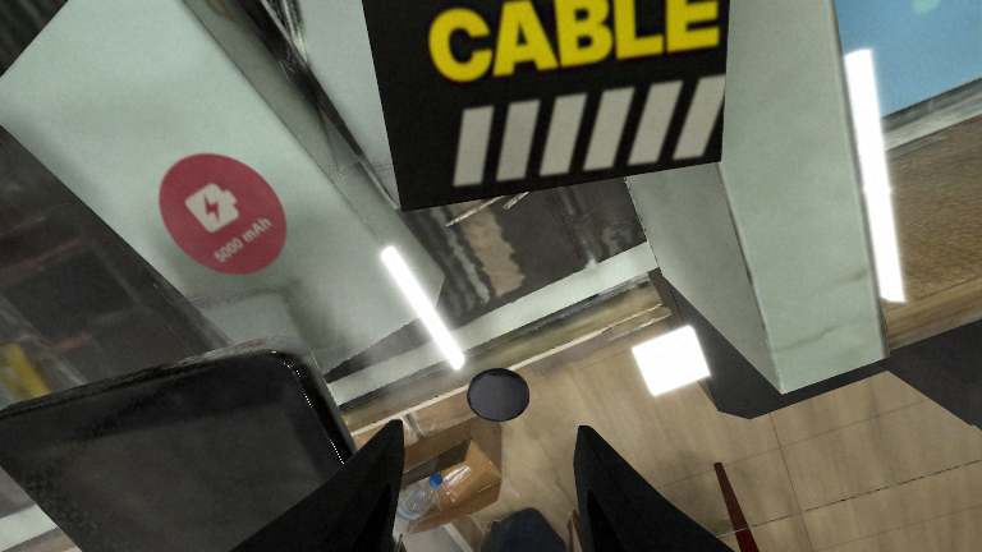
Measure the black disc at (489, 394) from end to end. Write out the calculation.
True span ~ 1.9 cm
Edges: (467, 394), (529, 394)
Apparent span = 529 - 467 = 62 px
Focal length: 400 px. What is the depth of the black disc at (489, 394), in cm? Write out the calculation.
Distance from the camera = focal length * true span / apparent span = 400 * 1.9 / 62 = 12.3 cm
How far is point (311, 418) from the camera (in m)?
0.12
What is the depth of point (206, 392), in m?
0.12
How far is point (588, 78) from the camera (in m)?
0.07
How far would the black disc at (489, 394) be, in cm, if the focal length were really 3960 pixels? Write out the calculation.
Distance from the camera = focal length * true span / apparent span = 3960 * 1.9 / 62 = 121.4 cm
